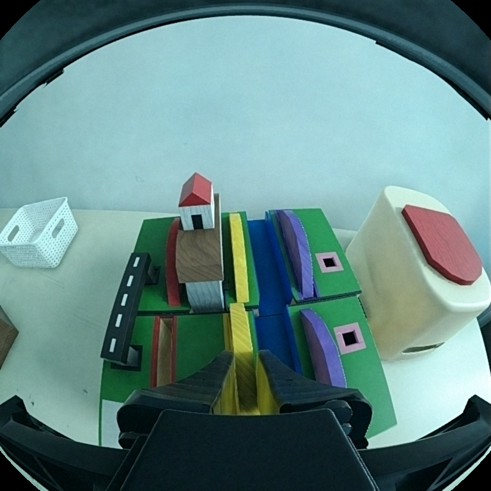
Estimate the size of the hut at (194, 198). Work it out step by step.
Actual span ≈ 4.4 cm
Edges: (193, 173), (197, 229)
Apparent span = √((197 − 193)² + (229 − 173)²) = 56 px
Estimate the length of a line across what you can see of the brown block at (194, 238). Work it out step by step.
Actual span ≈ 3.5 cm
Edges: (176, 239), (221, 237)
Apparent span = √((221 − 176)² + (239 − 237)²) = 45 px
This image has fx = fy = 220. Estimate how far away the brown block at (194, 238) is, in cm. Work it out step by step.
Distance from the camera = focal length × actual span / apparent span = 220 × 3.5 / 45 = 17.1 cm
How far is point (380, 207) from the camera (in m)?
0.278
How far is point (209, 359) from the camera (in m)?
0.146
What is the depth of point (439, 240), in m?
0.198
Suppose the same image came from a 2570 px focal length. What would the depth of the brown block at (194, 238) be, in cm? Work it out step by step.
Distance from the camera = focal length × actual span / apparent span = 2570 × 3.5 / 45 = 199.9 cm
